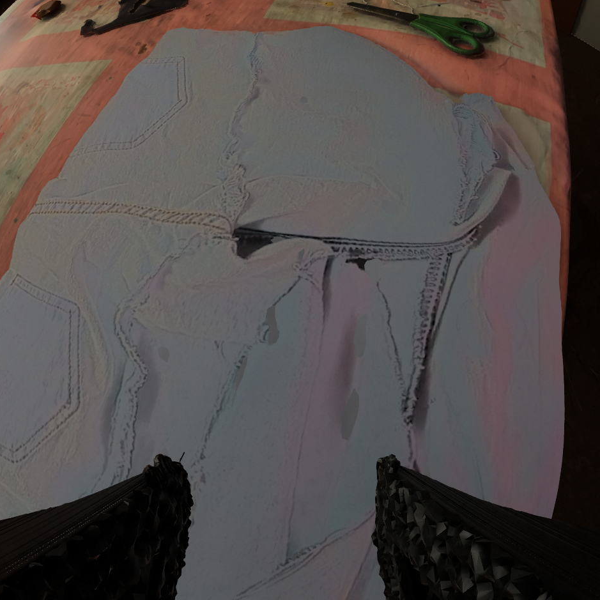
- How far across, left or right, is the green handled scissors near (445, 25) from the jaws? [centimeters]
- 13.6 cm to the right
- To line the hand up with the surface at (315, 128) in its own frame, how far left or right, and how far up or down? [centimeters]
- 2.2 cm to the right and 11.2 cm up
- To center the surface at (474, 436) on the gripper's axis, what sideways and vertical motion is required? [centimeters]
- 9.3 cm to the right and 4.5 cm down
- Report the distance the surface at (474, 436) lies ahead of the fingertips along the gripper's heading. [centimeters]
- 9.0 cm
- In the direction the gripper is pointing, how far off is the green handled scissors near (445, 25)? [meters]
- 0.247 m
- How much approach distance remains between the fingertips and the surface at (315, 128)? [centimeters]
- 20.1 cm
